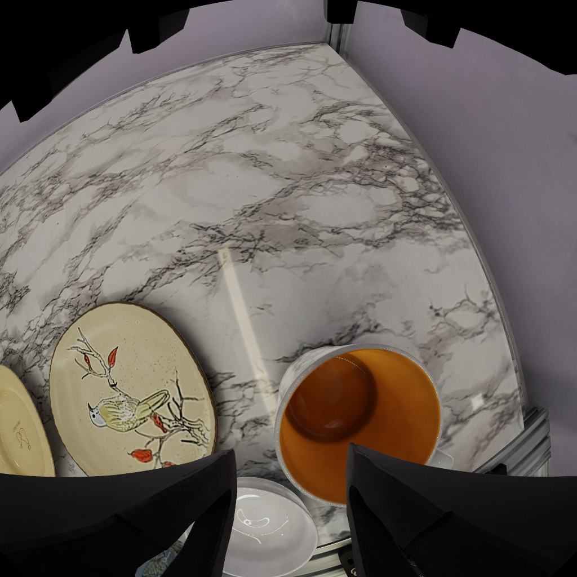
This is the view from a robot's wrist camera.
Compute the depth of the point at 306,150 in camera coordinates. Use cm. Roughly is fine. Leave out the unit.
Answer: 29
I'd like the distance from the camera to the beige plate seen at 152,390. Use cm. Roughly is fine. Leave out the unit.
Answer: 21
Depth of the point at 91,363 from the viewer? Use cm. Roughly is fine. Leave out the unit.
Answer: 22
Is the camera more than 50 cm away from the point at 116,218?
Answer: No.
What's nearer the camera in this picture, the point at 506,334 or the point at 107,292?
Answer: point at 107,292
Give me the range from the camera to the point at 438,202. Use cm. Roughly is fine. Leave out the unit.
Answer: 28
is the point at 300,380 further away than 20 cm from cam
Answer: No.
How far apart are the beige plate seen at 152,390 and the point at 107,292 in real space, point to point? Use cm. Roughly is fine. Leave out the unit.
Answer: 12
